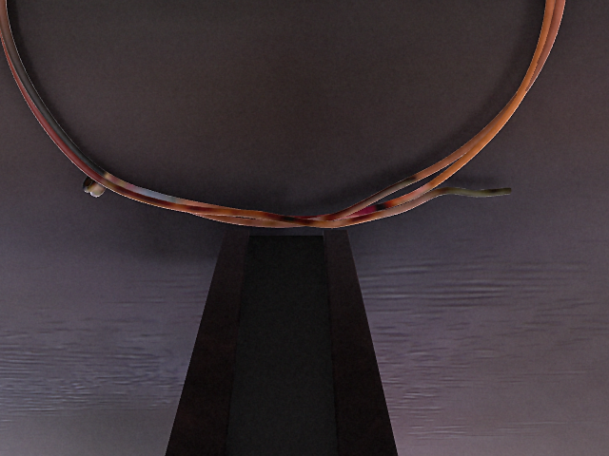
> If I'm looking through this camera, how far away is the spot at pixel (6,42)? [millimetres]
72 millimetres
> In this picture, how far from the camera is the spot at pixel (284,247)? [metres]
0.088 metres
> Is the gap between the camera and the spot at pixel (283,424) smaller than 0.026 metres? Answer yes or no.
No
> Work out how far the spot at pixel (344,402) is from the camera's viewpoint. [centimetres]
6.4 centimetres
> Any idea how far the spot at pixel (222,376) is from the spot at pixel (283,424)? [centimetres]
1.1 centimetres
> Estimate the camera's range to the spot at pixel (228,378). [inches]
2.6 inches
